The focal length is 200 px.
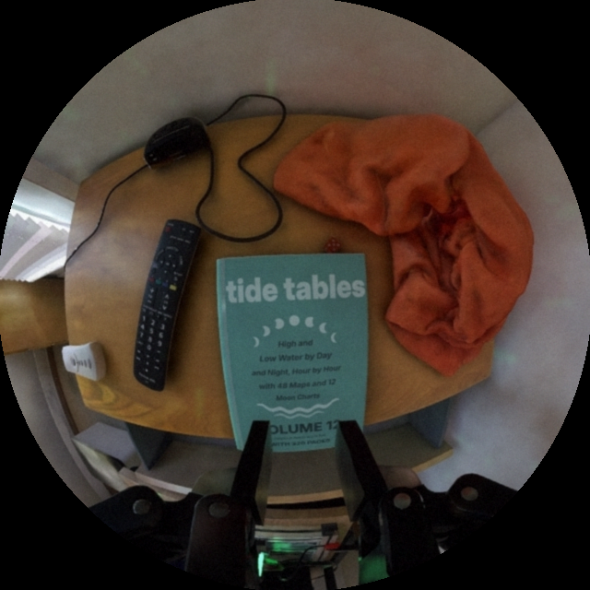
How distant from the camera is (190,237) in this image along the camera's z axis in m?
0.202

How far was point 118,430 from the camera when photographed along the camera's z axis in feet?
2.890

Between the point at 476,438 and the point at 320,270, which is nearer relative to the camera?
the point at 320,270

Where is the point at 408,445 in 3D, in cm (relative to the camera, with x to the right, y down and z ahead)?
(29.2, 38.7, 36.8)

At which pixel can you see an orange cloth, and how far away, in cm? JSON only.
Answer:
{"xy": [387, 159], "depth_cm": 15.3}

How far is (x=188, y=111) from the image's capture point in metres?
0.204

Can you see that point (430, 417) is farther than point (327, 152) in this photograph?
Yes

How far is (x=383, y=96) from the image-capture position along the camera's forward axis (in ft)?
0.663

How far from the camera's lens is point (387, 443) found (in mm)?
400

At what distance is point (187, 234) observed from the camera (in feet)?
0.660

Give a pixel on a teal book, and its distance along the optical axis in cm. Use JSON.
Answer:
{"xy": [277, 333], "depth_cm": 20.5}

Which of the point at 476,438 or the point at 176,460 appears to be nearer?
the point at 476,438

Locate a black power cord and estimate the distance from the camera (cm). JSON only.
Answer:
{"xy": [198, 209], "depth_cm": 20.5}

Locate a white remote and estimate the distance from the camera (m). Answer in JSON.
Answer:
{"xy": [87, 361], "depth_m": 0.184}

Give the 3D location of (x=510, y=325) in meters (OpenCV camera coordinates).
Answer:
(0.433, 0.062, 0.245)

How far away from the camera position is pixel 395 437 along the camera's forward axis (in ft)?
1.372

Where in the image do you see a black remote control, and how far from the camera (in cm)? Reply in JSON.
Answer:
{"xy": [173, 277], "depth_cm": 20.1}

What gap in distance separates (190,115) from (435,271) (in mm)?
436

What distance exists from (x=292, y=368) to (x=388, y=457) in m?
0.415

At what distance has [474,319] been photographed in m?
0.162

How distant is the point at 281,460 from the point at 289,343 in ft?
1.350

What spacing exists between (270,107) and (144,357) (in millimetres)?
416
